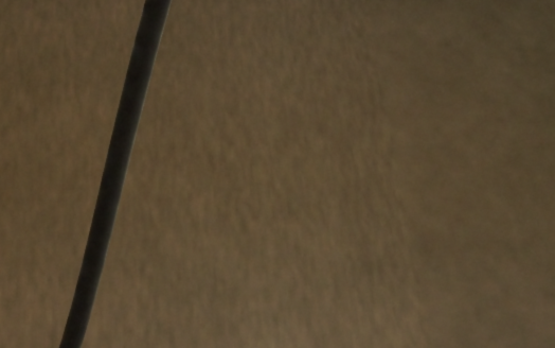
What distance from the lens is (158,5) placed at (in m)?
0.341

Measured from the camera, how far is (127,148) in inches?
14.49

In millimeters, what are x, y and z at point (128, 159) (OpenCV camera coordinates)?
(-27, -3, 371)

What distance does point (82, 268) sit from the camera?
39.8cm

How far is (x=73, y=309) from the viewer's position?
408mm

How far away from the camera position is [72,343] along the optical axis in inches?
16.37

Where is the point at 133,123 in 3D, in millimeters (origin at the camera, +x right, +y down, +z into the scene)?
(-25, -9, 363)

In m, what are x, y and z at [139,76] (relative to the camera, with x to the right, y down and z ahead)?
(-0.024, -0.017, 0.354)

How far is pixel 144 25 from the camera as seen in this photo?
0.345 meters

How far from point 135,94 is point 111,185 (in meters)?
0.025

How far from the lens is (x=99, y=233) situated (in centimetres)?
38.7

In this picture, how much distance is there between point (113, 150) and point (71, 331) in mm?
58

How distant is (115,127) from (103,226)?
0.027 meters

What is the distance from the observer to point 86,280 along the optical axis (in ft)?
1.308

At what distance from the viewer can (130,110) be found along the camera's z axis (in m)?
0.360
